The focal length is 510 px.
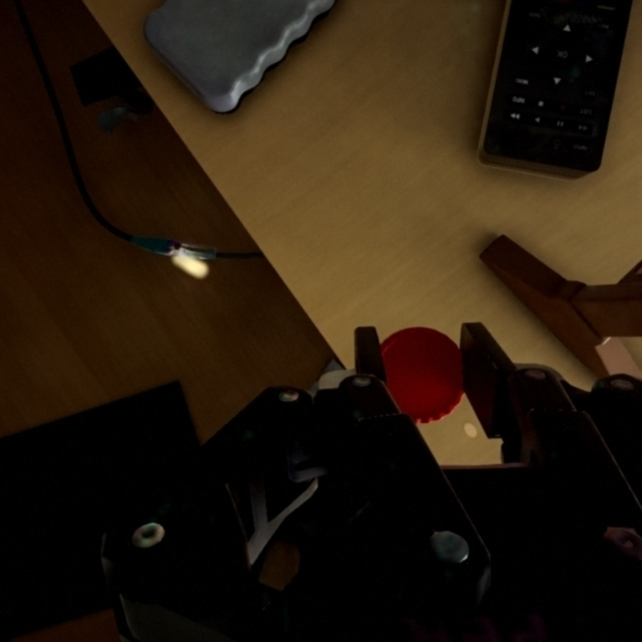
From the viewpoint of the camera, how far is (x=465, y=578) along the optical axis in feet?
0.223

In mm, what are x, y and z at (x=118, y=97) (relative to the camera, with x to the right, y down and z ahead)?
(-373, -411, 932)

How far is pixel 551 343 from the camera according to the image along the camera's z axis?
0.847 ft

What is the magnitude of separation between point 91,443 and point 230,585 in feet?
3.486

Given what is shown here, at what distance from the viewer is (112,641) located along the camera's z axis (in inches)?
40.32

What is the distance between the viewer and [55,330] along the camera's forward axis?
1.028 metres

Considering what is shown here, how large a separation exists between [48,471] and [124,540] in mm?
1110

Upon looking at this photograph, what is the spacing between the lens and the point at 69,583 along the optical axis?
3.359 feet

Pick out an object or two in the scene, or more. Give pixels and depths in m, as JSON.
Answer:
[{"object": "remote control", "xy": [532, 121], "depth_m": 0.232}, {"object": "brown game rack", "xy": [586, 335], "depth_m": 0.232}]

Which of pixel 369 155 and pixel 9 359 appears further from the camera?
pixel 9 359

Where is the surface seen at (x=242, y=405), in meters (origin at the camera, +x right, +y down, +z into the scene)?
(-0.156, 0.169, 1.012)

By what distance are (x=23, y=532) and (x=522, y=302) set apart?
1132 millimetres

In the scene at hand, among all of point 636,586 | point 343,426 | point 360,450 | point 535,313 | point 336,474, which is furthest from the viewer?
point 336,474

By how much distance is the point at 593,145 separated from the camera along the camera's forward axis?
0.759ft

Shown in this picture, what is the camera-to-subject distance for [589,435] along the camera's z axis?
0.095 metres

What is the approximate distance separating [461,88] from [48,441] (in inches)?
41.37

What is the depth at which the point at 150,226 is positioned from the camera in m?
1.019

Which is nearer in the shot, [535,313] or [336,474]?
[535,313]
